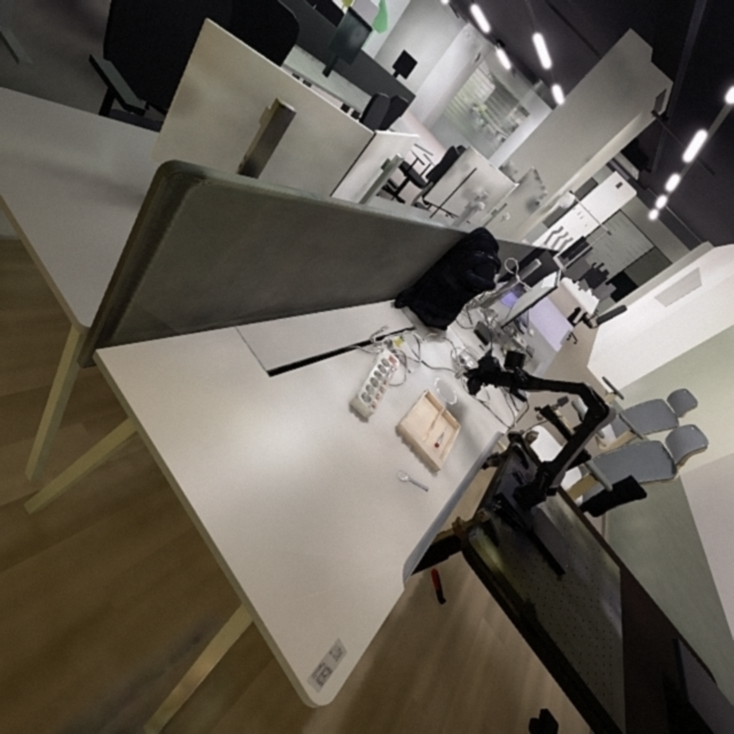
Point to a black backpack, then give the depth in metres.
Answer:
[461,263], 1.655 metres

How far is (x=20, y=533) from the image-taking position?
3.592 ft

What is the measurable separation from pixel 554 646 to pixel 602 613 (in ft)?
1.179

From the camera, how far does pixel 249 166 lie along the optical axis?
112.5 cm

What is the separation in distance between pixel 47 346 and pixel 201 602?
103.1 centimetres

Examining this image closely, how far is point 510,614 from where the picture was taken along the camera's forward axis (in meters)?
1.077

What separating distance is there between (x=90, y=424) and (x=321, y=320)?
0.867 m

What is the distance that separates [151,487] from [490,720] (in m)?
1.677

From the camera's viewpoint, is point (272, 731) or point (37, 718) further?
point (272, 731)

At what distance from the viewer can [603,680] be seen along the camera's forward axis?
110.1cm

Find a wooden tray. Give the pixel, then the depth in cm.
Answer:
(421,418), 136.4 cm

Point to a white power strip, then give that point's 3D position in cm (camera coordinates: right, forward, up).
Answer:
(372, 391), at (1.6, 122.0, -7.4)

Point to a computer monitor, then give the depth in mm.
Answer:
(522,306), 2308 mm

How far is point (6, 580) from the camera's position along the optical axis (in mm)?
1025

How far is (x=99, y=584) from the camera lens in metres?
1.139

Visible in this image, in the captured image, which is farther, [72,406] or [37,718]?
[72,406]

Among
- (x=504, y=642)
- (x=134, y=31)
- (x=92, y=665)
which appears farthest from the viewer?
(x=504, y=642)

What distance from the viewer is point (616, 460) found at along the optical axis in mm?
2662

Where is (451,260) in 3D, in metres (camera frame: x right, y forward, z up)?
(0.351, 1.681, 0.441)

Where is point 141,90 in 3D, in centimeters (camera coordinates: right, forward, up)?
(-95.3, 170.8, 117.1)

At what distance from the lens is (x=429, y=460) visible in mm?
1219
